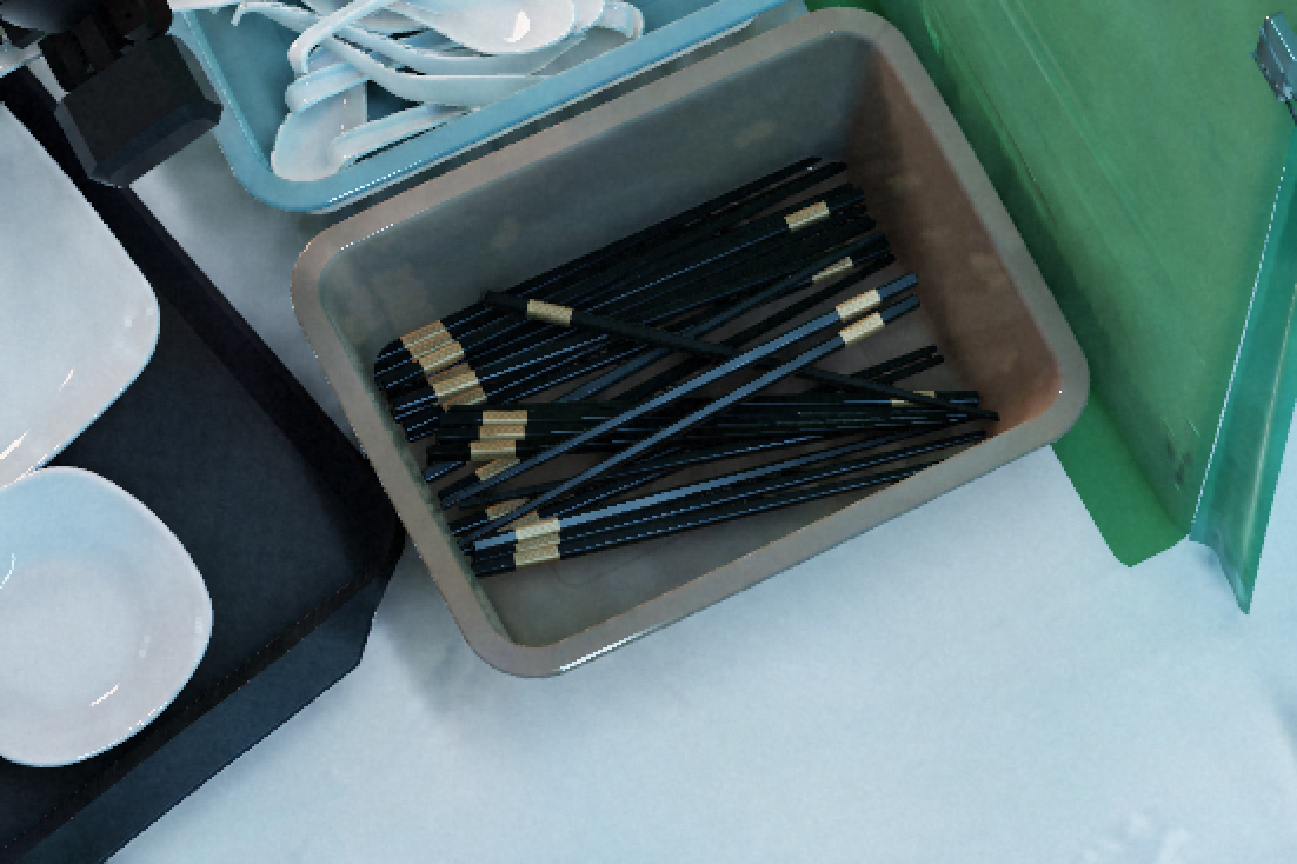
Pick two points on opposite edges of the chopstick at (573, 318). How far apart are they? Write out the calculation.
True size ≈ 11.4 cm
Opposite edges: (485, 298), (733, 355)
Size in pixels = √((733 - 485)² + (355 - 298)²) = 254 px
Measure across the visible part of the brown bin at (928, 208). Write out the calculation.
True size ≈ 30.3 cm
Opposite edges: (381, 483), (995, 189)
Size in pixels = √((995 - 381)² + (483 - 189)²) = 681 px
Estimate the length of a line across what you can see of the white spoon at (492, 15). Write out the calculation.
True size ≈ 8.2 cm
Opposite edges: (403, 15), (576, 15)
Size in pixels = 576 - 403 = 173 px
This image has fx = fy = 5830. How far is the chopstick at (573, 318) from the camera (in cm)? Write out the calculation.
Depth = focal length · true size / size in pixels = 5830 · 11.4 / 254 = 261.7 cm
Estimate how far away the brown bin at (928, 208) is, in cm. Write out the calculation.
Depth = focal length · true size / size in pixels = 5830 · 30.3 / 681 = 259.4 cm
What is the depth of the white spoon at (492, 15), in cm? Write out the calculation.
Depth = focal length · true size / size in pixels = 5830 · 8.2 / 173 = 276.3 cm
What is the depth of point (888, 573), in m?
2.607
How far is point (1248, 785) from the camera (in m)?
2.578
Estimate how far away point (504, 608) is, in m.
2.586
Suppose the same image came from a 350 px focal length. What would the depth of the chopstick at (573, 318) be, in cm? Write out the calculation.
Depth = focal length · true size / size in pixels = 350 · 11.4 / 254 = 15.7 cm
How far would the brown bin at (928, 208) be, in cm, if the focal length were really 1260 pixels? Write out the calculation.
Depth = focal length · true size / size in pixels = 1260 · 30.3 / 681 = 56.1 cm
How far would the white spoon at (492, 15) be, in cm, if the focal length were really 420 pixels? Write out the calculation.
Depth = focal length · true size / size in pixels = 420 · 8.2 / 173 = 19.9 cm
